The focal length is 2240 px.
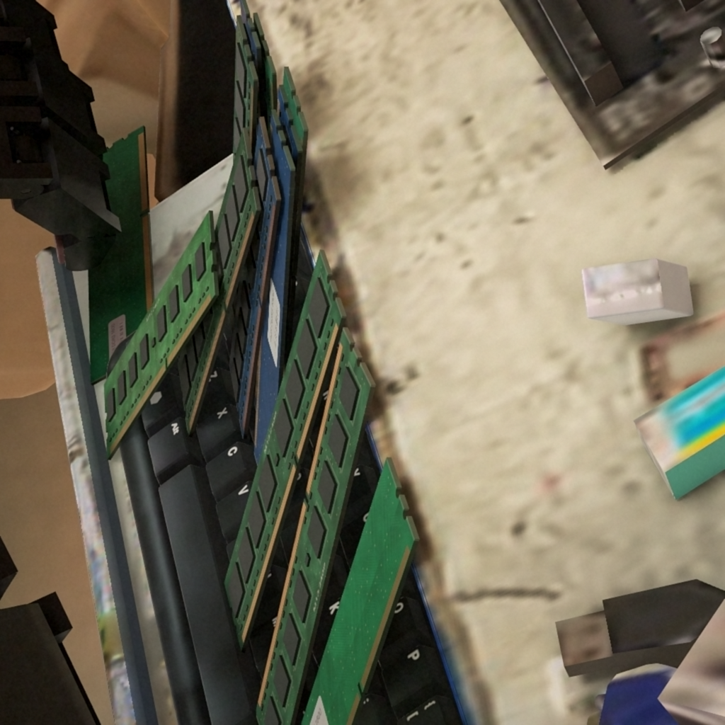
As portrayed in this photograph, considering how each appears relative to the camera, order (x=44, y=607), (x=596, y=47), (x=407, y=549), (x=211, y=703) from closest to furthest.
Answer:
(x=44, y=607)
(x=407, y=549)
(x=596, y=47)
(x=211, y=703)

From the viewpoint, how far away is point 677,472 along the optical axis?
0.515 meters

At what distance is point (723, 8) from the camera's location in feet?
2.008

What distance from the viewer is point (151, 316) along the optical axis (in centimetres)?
76.7

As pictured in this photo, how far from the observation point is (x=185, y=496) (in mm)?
744

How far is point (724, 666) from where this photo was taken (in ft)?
0.860

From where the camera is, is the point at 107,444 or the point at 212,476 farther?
the point at 107,444

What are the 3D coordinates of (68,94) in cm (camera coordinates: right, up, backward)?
(-11.1, 10.1, -84.3)

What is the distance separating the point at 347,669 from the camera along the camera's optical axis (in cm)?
58.7

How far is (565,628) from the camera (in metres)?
0.504

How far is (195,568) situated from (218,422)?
5.8cm

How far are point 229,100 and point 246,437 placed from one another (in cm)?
89.6

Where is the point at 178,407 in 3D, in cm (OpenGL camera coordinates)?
(-6.3, -1.6, -77.5)

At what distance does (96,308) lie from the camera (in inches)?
34.22

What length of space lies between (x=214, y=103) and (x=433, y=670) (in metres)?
1.032

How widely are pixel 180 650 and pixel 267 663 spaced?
2.43 inches

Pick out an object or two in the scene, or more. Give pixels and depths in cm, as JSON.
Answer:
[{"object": "ram module", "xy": [126, 391], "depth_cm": 79.2}, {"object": "small eraser", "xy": [642, 292], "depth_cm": 54.2}]
